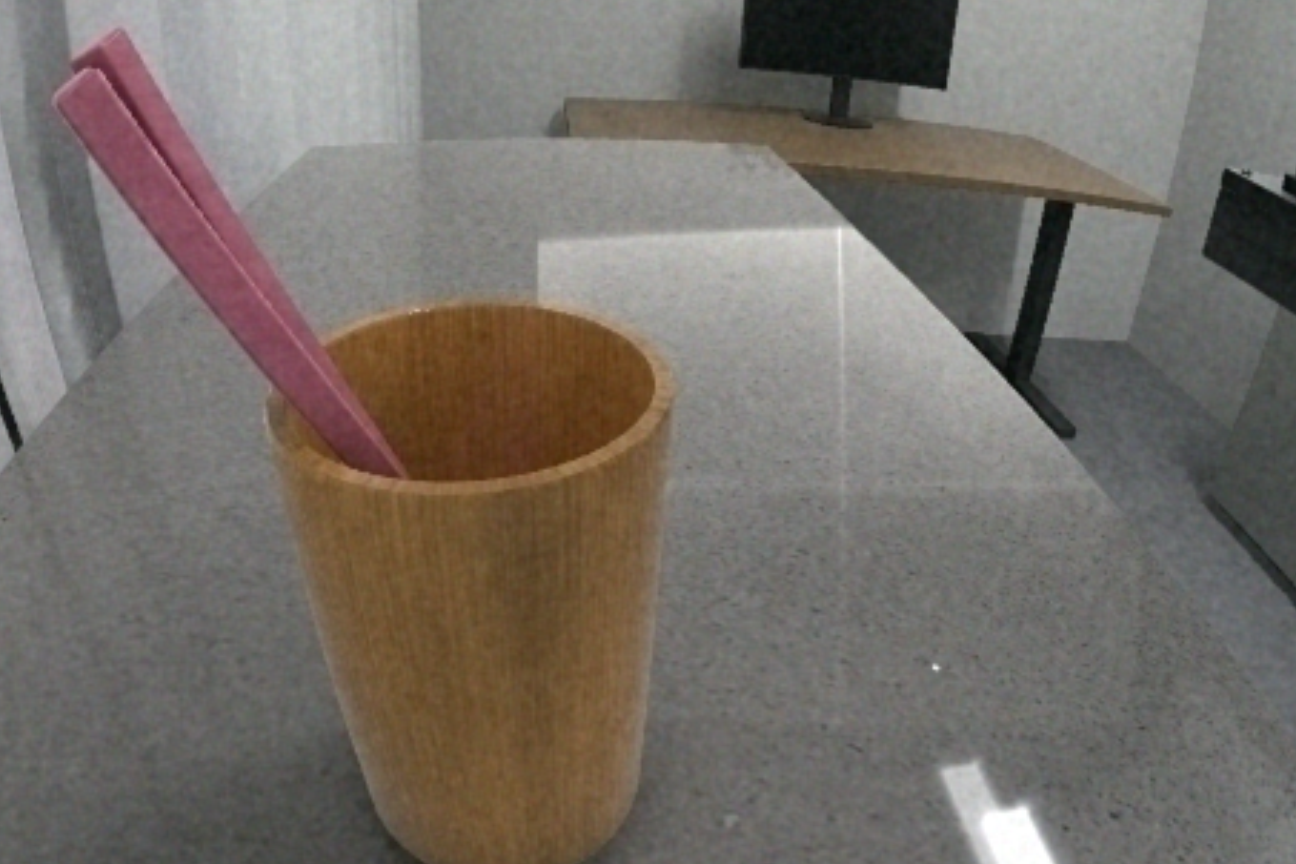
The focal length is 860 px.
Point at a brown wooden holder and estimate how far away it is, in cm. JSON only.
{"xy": [479, 553], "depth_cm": 14.1}
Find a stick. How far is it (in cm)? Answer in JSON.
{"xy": [318, 404], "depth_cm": 14.2}
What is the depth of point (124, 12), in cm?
48.2
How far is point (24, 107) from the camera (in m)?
0.428
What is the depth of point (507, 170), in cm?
81.6
